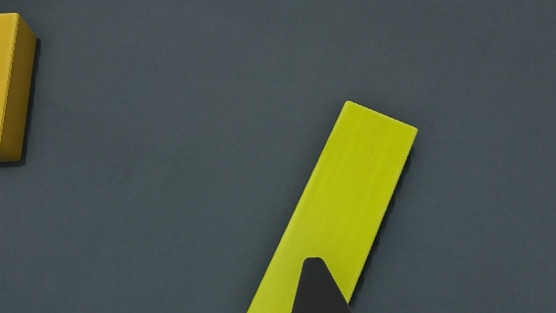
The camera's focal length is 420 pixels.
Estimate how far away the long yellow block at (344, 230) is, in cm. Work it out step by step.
True size ≈ 3.0 cm
Opposite edges: (295, 207), (372, 244)
Size in pixels = sqrt((372 - 295)^2 + (244 - 207)^2) = 85 px
Depth = focal length * true size / size in pixels = 420 * 3.0 / 85 = 14.8 cm
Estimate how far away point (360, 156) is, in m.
0.156
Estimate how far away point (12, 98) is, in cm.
16.6
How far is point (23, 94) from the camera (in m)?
0.174
